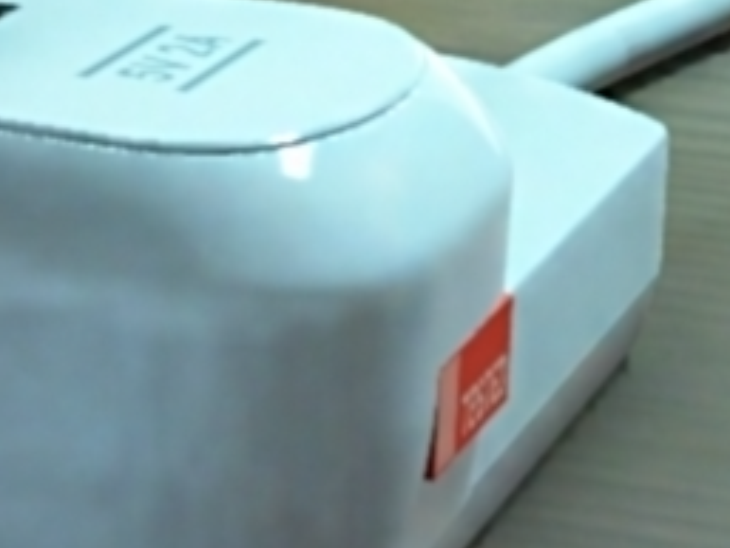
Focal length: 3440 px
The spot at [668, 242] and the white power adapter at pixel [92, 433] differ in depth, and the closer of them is the white power adapter at pixel [92, 433].
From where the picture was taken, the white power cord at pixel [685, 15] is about 46 cm away.
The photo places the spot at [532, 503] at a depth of 32 cm.
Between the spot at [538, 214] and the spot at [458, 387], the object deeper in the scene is the spot at [538, 214].
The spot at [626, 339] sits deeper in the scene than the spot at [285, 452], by 13 cm.
